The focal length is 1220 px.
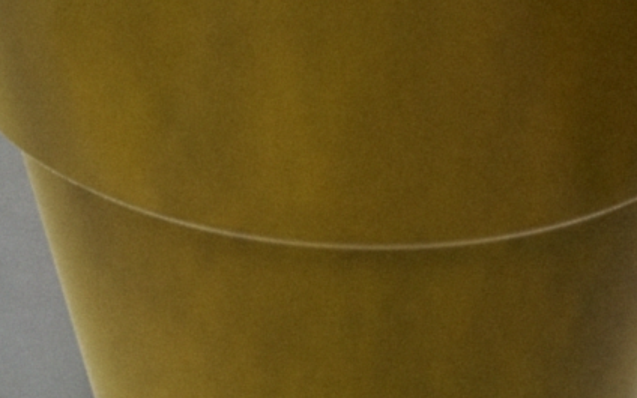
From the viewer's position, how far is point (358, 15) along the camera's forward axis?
60 mm

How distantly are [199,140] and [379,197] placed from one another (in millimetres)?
11

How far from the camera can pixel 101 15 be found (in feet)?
0.212

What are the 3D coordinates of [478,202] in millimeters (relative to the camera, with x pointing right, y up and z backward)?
(9, 0, -69)

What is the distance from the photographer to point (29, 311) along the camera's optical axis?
6.03 inches

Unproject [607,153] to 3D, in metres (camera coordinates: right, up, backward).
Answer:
(0.017, 0.003, -0.070)

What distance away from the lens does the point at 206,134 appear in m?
0.067

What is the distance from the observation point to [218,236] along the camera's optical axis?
7.6 centimetres

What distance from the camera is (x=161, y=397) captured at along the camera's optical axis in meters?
0.091

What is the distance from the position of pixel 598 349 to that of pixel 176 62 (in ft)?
0.131

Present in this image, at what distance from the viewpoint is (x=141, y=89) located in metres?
0.067

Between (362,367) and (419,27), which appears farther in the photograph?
(362,367)

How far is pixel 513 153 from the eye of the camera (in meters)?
0.067

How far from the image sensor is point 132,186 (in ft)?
0.240

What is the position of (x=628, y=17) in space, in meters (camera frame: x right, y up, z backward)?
(0.016, 0.010, -0.063)

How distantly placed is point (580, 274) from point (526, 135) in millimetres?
17
